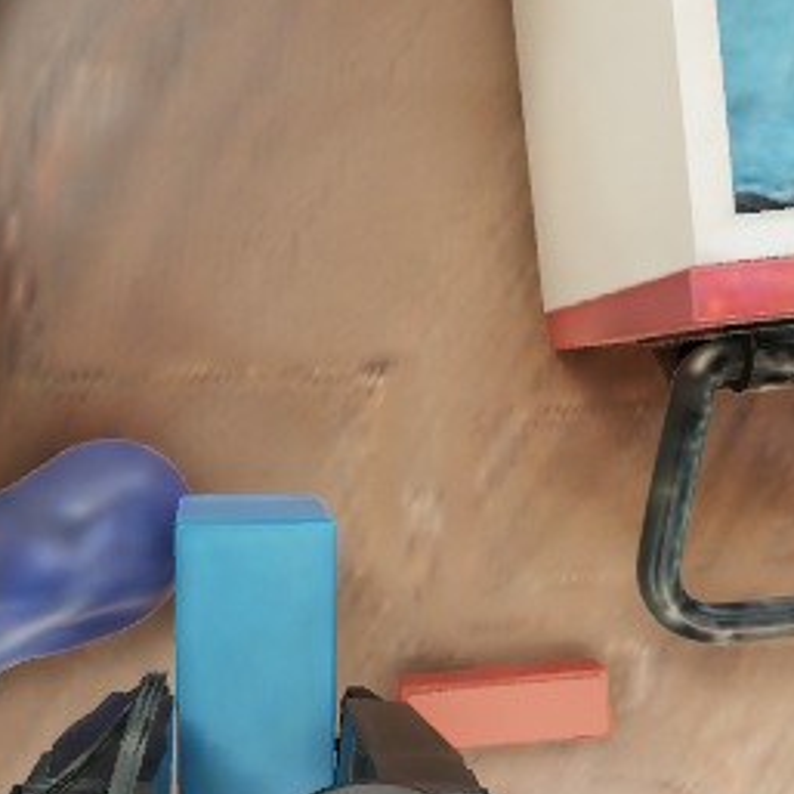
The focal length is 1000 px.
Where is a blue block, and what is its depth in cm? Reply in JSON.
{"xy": [267, 619], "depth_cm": 17.5}
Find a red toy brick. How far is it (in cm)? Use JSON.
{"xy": [483, 721], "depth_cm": 23.0}
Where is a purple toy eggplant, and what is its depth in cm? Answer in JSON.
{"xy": [60, 588], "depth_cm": 20.2}
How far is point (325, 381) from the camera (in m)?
0.238
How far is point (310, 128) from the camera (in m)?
0.234
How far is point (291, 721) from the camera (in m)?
0.177
